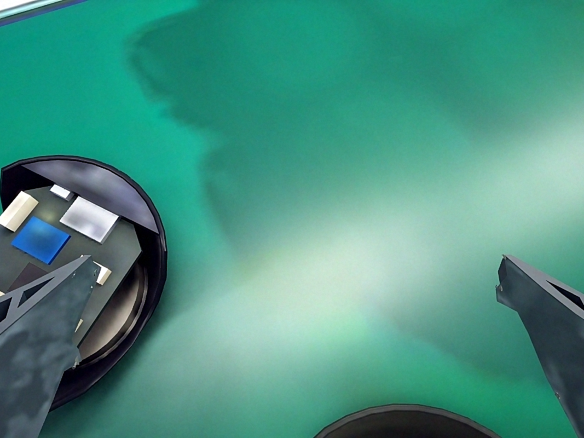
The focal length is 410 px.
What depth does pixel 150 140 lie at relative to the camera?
182mm

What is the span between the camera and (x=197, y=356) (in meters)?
0.14

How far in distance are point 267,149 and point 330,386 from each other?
0.10m

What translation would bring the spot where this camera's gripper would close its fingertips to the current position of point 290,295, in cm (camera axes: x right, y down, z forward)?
(-0.2, 1.5, 6.5)

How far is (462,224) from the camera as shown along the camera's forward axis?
0.548 feet

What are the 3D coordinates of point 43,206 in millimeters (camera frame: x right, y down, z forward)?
(-83, -4, 136)

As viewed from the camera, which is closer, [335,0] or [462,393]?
[462,393]

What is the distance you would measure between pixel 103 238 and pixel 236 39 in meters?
0.13

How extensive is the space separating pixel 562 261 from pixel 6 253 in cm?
19.8

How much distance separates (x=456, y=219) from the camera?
0.551 ft

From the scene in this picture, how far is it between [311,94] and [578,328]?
15.4 centimetres

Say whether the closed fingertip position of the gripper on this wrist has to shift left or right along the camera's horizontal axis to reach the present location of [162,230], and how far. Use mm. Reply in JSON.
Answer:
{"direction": "left", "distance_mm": 41}

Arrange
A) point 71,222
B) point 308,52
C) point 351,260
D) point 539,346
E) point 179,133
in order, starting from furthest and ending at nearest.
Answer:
1. point 308,52
2. point 179,133
3. point 351,260
4. point 71,222
5. point 539,346

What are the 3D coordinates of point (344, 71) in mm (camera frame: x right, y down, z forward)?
(25, -71, 199)

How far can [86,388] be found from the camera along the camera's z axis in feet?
0.40

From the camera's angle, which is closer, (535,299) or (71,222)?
(535,299)

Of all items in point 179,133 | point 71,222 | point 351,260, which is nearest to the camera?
point 71,222

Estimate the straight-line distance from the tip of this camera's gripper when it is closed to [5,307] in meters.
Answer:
0.05

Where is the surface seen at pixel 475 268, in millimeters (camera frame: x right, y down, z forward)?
(70, 19, 160)

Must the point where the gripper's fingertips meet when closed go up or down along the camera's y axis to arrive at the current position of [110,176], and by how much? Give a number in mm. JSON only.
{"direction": "up", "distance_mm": 29}

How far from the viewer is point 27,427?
0.204ft

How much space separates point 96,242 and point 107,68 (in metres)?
0.11

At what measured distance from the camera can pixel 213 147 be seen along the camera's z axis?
0.18 m

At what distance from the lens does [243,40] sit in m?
0.21

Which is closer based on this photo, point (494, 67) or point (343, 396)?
point (343, 396)

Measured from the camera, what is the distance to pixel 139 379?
14.2cm
